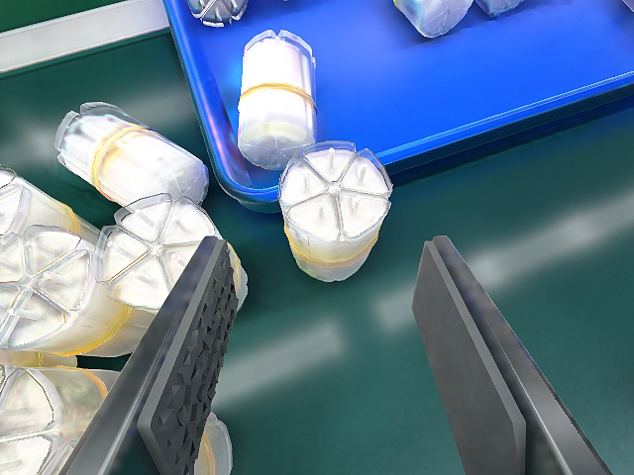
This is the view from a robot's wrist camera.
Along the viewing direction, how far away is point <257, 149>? 16.7 cm
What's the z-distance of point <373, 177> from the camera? 12.4 cm
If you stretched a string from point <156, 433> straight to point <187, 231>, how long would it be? 7.4 cm
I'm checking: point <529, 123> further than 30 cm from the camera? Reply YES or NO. NO
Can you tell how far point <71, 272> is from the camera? 11.1 cm
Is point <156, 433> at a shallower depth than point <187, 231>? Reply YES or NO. YES
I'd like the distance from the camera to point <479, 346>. 6.1 cm
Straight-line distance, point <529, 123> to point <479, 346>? 17.2 cm
